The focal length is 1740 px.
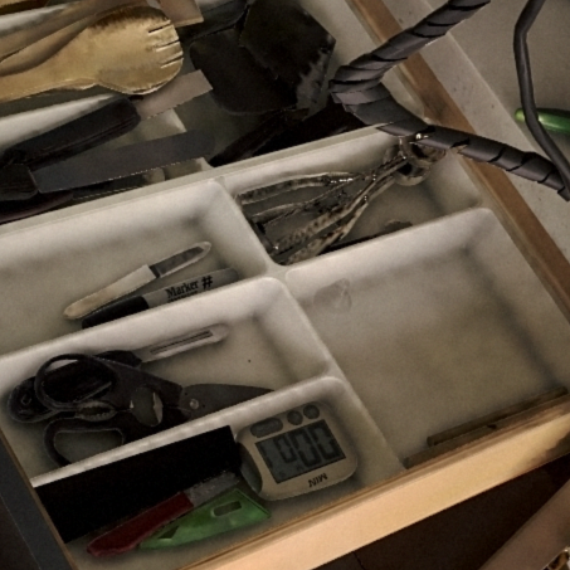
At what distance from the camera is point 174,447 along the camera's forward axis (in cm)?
120.0

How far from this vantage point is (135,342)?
126.1 cm

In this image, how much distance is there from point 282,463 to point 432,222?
26.0 centimetres

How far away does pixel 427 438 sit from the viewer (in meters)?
1.321

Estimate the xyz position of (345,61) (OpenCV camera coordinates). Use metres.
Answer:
(0.053, -0.195, 1.518)

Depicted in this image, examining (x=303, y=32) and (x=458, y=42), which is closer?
(x=458, y=42)

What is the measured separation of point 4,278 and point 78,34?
219mm

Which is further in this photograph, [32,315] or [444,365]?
[444,365]

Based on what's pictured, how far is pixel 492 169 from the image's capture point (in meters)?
1.435

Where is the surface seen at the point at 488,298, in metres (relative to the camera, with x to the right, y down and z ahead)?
(0.167, 0.011, 1.432)

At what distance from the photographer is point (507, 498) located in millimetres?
1472

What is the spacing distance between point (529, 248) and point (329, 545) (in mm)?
346

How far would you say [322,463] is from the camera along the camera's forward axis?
1254 millimetres

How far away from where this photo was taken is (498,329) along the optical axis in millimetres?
1417

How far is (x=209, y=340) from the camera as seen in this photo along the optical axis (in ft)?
4.236

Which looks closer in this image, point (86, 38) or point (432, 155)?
point (86, 38)

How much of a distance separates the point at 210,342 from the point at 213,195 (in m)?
0.122
